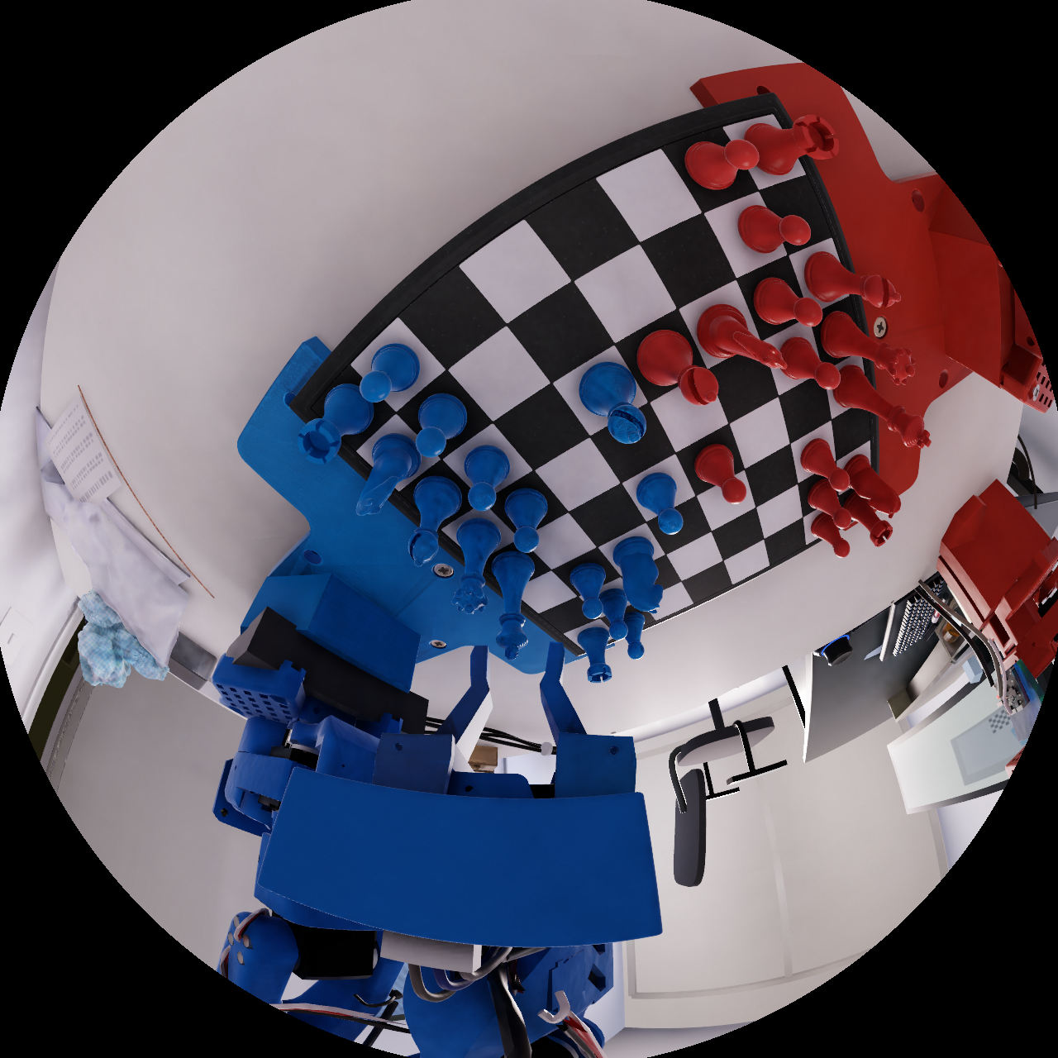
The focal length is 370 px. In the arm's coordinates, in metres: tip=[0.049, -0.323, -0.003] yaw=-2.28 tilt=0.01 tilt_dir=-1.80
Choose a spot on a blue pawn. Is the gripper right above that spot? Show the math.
Blue pawn: at (654, 487)
Going straight down, the gripper lands at: (533, 568)
Gap right in the picture: about 0.039 m
Gap up in the picture: about 0.042 m
Picture right, in the arm's axes = (cos(yaw), sin(yaw)) = (cos(-2.28), sin(-2.28)) = (-0.651, -0.759)
Picture up, in the arm's axes = (-sin(yaw), cos(yaw)) = (0.759, -0.651)
Move = gap right * picture right + gap up * picture up = 0.039 * (-0.651, -0.759) + 0.042 * (0.759, -0.651) = (0.006, -0.057) m
Target = tip + move = (0.049, -0.323) + (0.006, -0.057) = (0.055, -0.380) m
Length of the move = sqrt(0.006^2 + (-0.057)^2) = 0.057 m
Lined up (within 0.02 m)? 0.057 >= 0.02, so no
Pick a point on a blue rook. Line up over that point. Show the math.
Blue rook: at (328, 431)
Going straight down, the gripper lands at: (533, 568)
Gap right in the picture: about -0.054 m
Gap up in the picture: about 0.074 m
Picture right, in the arm's axes = (cos(yaw), sin(yaw)) = (cos(-2.28), sin(-2.28)) = (-0.651, -0.759)
Picture up, in the arm's axes = (-sin(yaw), cos(yaw)) = (0.759, -0.651)
Move = gap right * picture right + gap up * picture up = -0.054 * (-0.651, -0.759) + 0.074 * (0.759, -0.651) = (0.091, -0.007) m
Target = tip + move = (0.049, -0.323) + (0.091, -0.007) = (0.140, -0.330) m
Length of the move = sqrt(0.091^2 + (-0.007)^2) = 0.091 m
Already lined up (within 0.02 m)? 0.091 >= 0.02, so no
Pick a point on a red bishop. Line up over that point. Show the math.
Red bishop: at (831, 278)
Going straight down, the gripper lands at: (533, 568)
Gap right in the picture: about 0.085 m
Gap up in the picture: about 0.122 m
Picture right, in the arm's axes = (cos(yaw), sin(yaw)) = (cos(-2.28), sin(-2.28)) = (-0.651, -0.759)
Picture up, in the arm's axes = (-sin(yaw), cos(yaw)) = (0.759, -0.651)
Move = gap right * picture right + gap up * picture up = 0.085 * (-0.651, -0.759) + 0.122 * (0.759, -0.651) = (0.037, -0.144) m
Target = tip + move = (0.049, -0.323) + (0.037, -0.144) = (0.086, -0.467) m
Length of the move = sqrt(0.037^2 + (-0.144)^2) = 0.149 m
Already lined up (within 0.02 m)? 0.149 >= 0.02, so no
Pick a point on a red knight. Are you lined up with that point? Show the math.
Red knight: at (887, 497)
Going straight down, the gripper lands at: (533, 568)
Gap right in the picture: about 0.140 m
Gap up in the picture: about 0.055 m
Picture right, in the arm's axes = (cos(yaw), sin(yaw)) = (cos(-2.28), sin(-2.28)) = (-0.651, -0.759)
Picture up, in the arm's axes = (-sin(yaw), cos(yaw)) = (0.759, -0.651)
Move = gap right * picture right + gap up * picture up = 0.140 * (-0.651, -0.759) + 0.055 * (0.759, -0.651) = (-0.049, -0.142) m
Target = tip + move = (0.049, -0.323) + (-0.049, -0.142) = (0.000, -0.465) m
Length of the move = sqrt((-0.049)^2 + (-0.142)^2) = 0.150 m
Lined up (within 0.02 m)? 0.150 >= 0.02, so no
